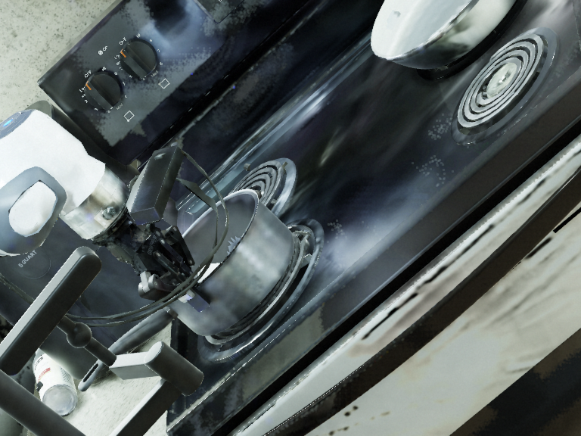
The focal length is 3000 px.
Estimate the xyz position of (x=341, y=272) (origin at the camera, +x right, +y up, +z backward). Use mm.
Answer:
(65, -69, -3792)

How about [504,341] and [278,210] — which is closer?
[504,341]

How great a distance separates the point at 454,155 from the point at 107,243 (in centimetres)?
45.1

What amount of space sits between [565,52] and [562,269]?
10.60 inches

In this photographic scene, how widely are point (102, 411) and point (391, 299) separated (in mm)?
653

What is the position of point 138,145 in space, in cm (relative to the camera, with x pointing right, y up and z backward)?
(-21.8, 10.3, -428.6)

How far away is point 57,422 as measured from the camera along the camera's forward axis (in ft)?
11.176

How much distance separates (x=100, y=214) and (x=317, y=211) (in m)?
0.357

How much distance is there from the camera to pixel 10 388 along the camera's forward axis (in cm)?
338.1

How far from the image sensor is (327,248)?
387.5 centimetres

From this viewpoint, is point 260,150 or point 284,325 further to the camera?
point 260,150

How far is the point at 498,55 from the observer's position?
3.814 m

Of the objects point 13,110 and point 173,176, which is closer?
point 173,176

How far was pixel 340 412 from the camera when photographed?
3.840 metres

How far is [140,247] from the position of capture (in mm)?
3785

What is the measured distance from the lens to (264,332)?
3847mm

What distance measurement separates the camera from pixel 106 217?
12.291ft
